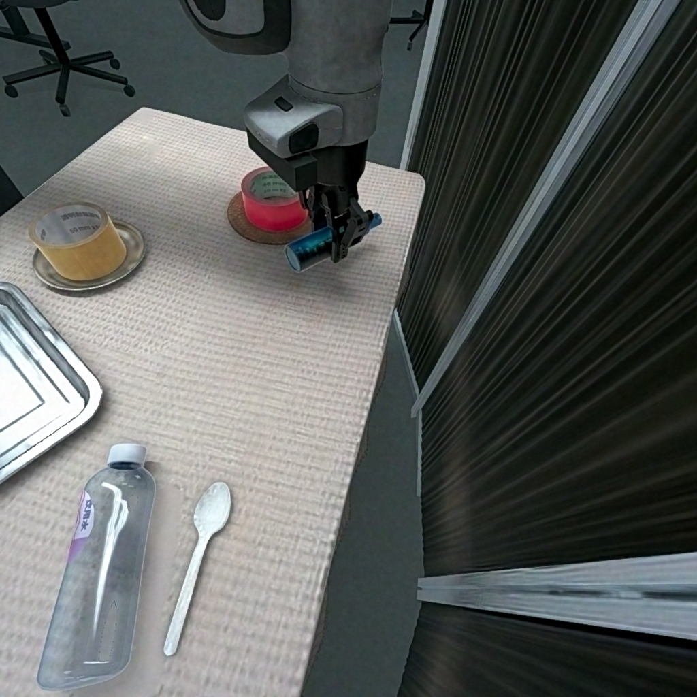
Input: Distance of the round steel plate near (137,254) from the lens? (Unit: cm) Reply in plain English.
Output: 52.9 cm from the camera.
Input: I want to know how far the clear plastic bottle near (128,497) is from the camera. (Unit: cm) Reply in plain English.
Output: Around 31.7 cm.
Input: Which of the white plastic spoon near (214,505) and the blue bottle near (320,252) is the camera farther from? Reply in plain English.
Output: The more distant is the blue bottle.
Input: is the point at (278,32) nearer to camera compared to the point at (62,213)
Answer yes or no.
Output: Yes
